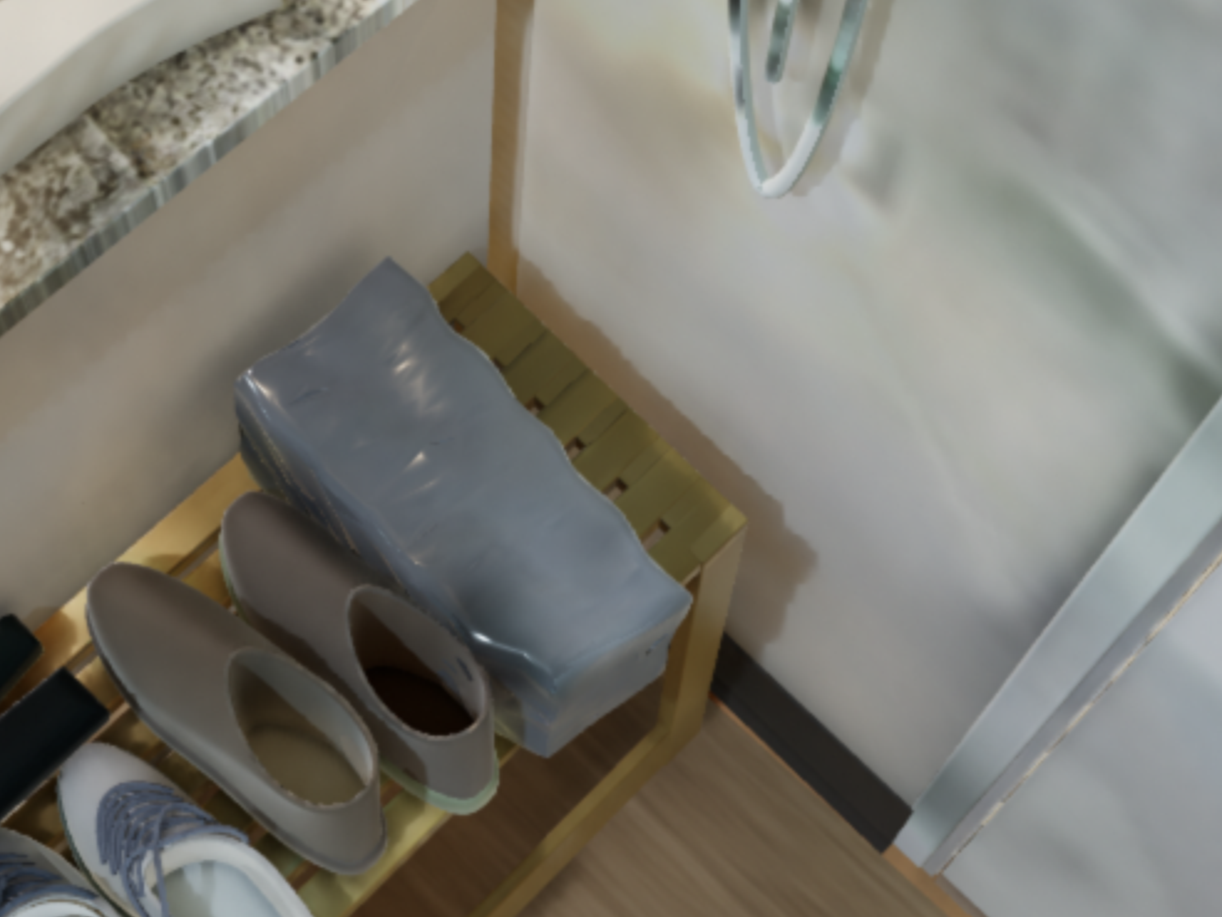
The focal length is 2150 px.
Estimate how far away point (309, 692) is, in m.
1.24
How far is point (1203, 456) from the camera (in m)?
1.05
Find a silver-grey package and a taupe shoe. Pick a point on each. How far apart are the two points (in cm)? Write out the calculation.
Silver-grey package: at (485, 520), depth ≈ 123.0 cm
Taupe shoe: at (175, 649), depth ≈ 123.7 cm
Offset in the image plane ≈ 19.3 cm
Depth offset = 123.7 − 123.0 = 0.7 cm
Total distance = √(offset in the image plane² + depth offset²) = √(19.3² + 0.7²) = 19.3 cm
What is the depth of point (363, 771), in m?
1.27
